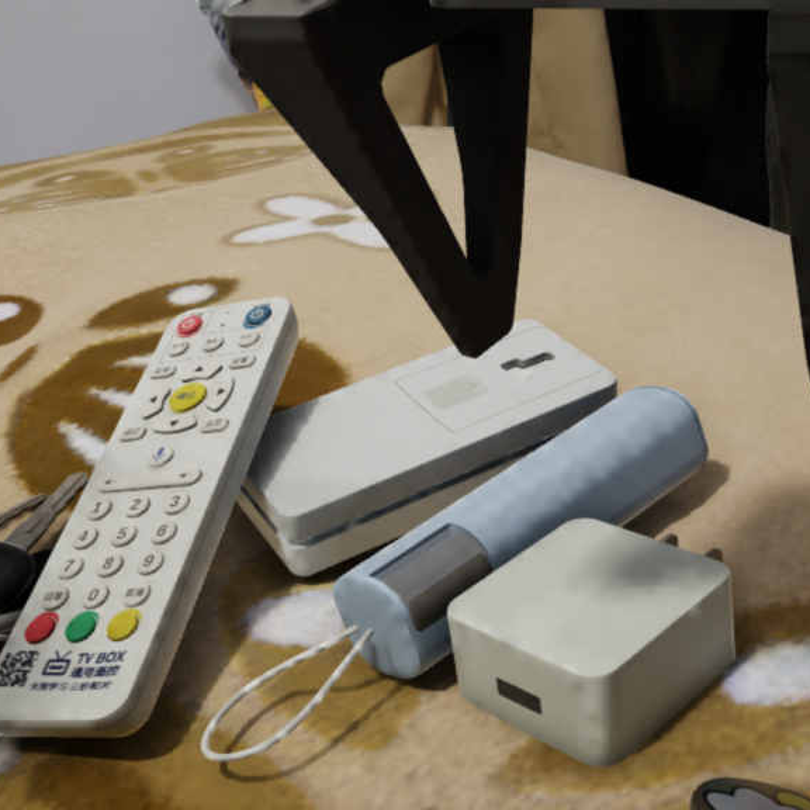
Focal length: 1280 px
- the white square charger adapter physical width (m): 0.057
